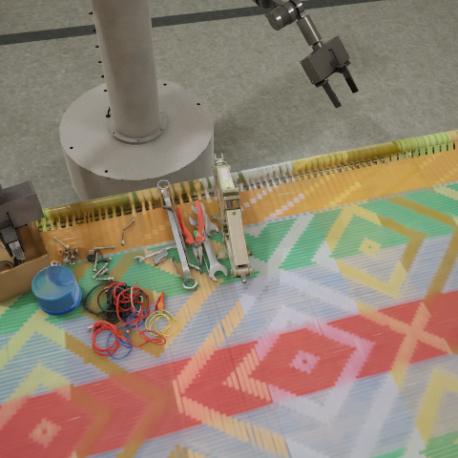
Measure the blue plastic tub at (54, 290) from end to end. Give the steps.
Real size ≈ 10.4 cm
Edges: (45, 268), (65, 308)
Apparent size = √((65 − 45)² + (308 − 268)²) = 45 px
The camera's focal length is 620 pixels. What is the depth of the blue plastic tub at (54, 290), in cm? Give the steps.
Depth = focal length × real size / apparent size = 620 × 10.4 / 45 = 143.3 cm
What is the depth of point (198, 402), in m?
1.320
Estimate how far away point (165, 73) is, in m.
2.690
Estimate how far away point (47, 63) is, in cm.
267.2
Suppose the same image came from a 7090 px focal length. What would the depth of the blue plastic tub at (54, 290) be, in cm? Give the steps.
Depth = focal length × real size / apparent size = 7090 × 10.4 / 45 = 1638.6 cm
